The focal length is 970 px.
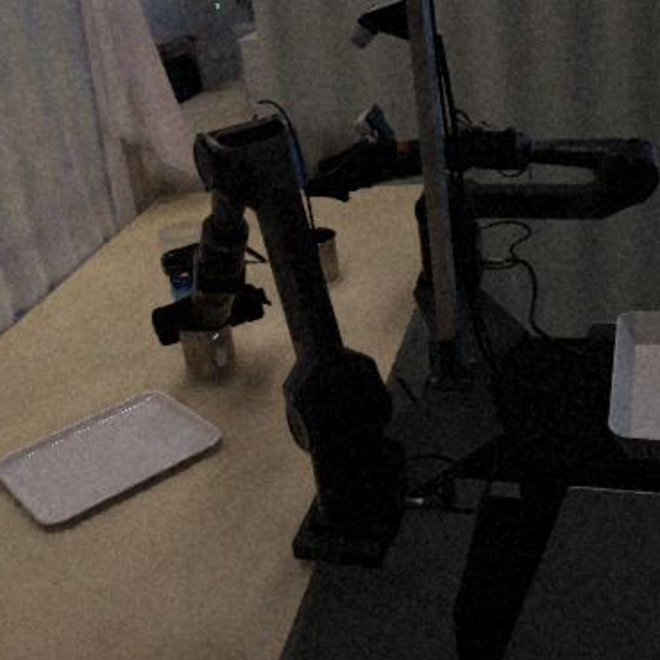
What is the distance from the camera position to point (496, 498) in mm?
1525

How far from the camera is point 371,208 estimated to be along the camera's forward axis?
2.00 meters

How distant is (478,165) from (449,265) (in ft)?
0.94

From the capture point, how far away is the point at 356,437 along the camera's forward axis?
102.0 centimetres

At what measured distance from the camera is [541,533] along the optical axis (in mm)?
1275

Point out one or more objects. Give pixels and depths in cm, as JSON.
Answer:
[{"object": "white tray", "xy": [135, 453], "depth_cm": 127.0}]

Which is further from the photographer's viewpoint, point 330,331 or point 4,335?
point 4,335

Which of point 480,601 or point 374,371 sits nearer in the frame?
point 374,371

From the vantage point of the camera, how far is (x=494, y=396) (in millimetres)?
1274

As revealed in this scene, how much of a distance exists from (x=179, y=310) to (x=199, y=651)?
52.8 cm

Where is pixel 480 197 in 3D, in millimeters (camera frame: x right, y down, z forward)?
(223, -199, 1467)

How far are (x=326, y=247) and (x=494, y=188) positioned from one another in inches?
12.67

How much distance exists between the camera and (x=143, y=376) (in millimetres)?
1466

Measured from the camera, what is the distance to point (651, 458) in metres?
1.12

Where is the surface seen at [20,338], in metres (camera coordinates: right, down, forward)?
(-0.529, 0.015, 1.638)

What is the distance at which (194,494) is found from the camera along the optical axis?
118.2 cm

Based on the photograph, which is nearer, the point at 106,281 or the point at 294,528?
the point at 294,528

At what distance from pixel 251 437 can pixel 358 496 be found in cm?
30.4
